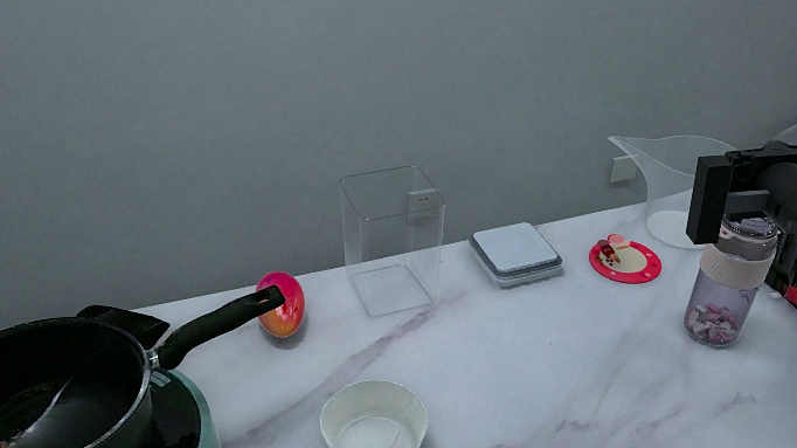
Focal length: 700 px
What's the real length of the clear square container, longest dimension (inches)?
~8.1in
